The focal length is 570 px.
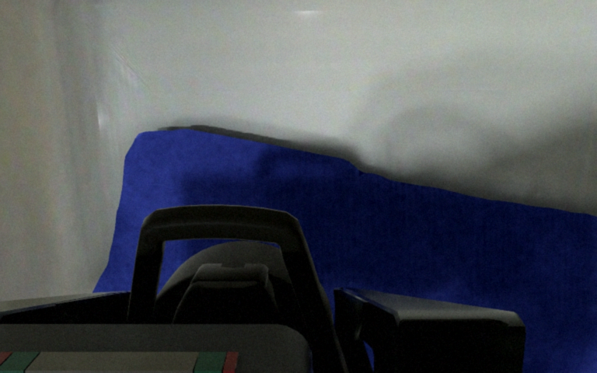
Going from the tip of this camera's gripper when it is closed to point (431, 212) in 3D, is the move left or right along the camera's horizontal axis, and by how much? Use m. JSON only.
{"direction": "right", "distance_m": 0.064}

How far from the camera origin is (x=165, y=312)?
13.7 centimetres

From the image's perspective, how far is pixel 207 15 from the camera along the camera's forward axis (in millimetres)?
209

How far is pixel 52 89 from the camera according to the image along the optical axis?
0.216 meters

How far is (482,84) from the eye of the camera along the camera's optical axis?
204 mm

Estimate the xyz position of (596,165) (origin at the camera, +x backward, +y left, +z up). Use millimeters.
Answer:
(-207, -107, 7)

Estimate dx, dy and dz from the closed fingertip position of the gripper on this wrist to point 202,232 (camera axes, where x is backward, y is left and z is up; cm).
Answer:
(5.2, 0.3, 2.9)

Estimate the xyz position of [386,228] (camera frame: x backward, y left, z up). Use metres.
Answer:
(-0.209, -0.032, -0.015)

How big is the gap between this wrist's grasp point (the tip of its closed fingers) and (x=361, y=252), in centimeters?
6.0

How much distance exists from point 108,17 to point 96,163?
0.057 meters

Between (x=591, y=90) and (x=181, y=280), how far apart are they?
0.154m

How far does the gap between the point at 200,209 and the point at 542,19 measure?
0.142 meters

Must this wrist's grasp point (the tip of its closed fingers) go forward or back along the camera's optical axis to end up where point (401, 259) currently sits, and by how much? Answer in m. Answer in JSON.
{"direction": "forward", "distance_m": 0.042}

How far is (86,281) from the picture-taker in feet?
0.795

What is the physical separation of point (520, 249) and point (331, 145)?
0.078 meters

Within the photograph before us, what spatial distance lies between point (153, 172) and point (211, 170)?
22mm

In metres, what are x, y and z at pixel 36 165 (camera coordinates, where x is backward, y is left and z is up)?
(-0.214, 0.098, 0.008)

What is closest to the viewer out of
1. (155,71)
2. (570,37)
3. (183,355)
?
(183,355)

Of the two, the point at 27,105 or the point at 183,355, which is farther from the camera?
the point at 27,105

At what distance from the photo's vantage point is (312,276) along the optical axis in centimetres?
12.5

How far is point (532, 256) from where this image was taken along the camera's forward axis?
0.205 meters

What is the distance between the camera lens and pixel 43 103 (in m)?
0.213

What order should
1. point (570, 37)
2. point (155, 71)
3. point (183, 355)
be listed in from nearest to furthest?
point (183, 355), point (570, 37), point (155, 71)

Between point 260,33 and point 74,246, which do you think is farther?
point 74,246

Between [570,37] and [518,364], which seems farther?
[570,37]

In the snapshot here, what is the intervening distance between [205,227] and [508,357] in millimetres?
61

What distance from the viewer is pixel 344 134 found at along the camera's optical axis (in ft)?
0.706
